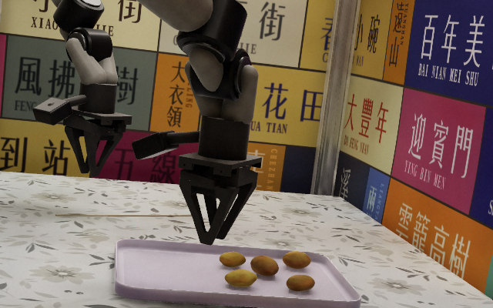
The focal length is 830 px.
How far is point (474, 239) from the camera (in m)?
1.215
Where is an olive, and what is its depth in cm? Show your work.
Position in the image: (231, 256)
Endpoints: (219, 259), (245, 259)
Size in the image = 245 - 219 = 26 px
True size ≈ 3.5 cm
Distance from the camera = focal length · true size / size in the image = 830 · 3.5 / 26 = 111.7 cm
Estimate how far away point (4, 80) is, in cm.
166.7
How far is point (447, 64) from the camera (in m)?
1.343
